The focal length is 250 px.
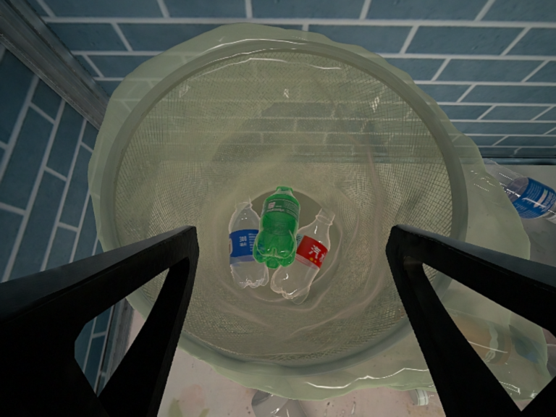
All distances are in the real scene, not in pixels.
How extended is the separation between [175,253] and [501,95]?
505mm

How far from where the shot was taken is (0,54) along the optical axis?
0.27m

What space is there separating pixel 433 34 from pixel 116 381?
0.40 m

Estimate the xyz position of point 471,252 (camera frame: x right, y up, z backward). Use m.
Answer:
(0.048, -0.011, -0.062)

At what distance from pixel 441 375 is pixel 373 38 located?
340 millimetres

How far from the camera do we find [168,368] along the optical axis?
0.07 meters

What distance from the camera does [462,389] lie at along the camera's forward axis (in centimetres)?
6.7

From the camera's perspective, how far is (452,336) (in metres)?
0.07

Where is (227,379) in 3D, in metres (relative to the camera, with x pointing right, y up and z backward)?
(-0.077, -0.262, -0.384)

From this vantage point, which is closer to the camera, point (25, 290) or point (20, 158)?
point (25, 290)

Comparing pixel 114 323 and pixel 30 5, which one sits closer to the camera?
pixel 30 5

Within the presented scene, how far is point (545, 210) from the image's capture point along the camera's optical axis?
1.354 ft

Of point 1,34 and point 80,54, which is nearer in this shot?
point 1,34

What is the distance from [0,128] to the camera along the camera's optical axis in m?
0.27

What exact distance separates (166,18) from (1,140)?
220mm

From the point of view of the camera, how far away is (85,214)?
0.38 meters

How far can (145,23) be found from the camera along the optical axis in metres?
0.28
